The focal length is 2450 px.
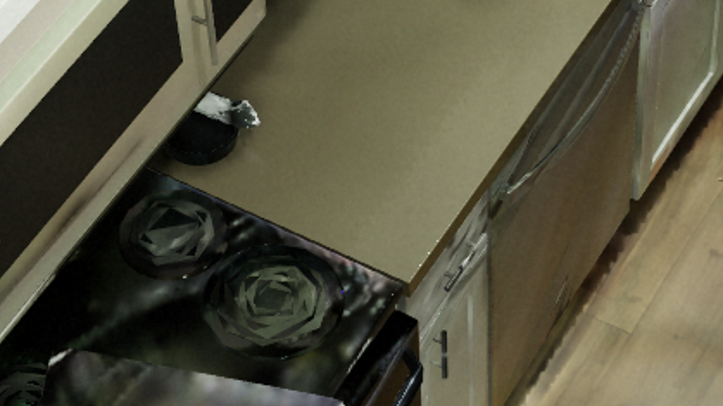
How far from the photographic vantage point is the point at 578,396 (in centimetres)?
498.6

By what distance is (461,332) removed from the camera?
4460 mm

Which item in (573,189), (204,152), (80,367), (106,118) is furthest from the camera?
(573,189)

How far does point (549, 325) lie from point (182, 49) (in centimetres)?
159.4

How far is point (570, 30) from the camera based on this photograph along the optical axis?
14.371 feet

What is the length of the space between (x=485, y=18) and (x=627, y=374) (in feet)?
3.180

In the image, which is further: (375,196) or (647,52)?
(647,52)

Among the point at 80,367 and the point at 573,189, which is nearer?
the point at 80,367

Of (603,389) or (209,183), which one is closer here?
(209,183)

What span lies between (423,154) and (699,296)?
113.5 centimetres

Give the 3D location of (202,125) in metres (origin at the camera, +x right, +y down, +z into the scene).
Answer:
(-0.276, -0.135, 4.261)

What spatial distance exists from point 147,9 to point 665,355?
77.80 inches

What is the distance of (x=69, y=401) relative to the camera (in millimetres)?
3868

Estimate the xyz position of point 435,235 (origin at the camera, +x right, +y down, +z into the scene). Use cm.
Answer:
(12.4, 5.5, 409.9)

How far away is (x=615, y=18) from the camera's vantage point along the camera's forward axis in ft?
14.861

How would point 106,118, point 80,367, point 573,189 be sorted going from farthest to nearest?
point 573,189, point 80,367, point 106,118

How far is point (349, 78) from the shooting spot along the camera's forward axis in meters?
4.329

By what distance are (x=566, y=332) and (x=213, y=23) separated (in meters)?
1.782

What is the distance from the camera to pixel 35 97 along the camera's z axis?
321.3cm

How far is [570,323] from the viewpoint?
5.102 metres

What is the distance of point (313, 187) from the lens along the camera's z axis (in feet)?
13.701

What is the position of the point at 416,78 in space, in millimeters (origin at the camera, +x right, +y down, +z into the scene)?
(97, -219, 4322)

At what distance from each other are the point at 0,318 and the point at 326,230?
87.5cm
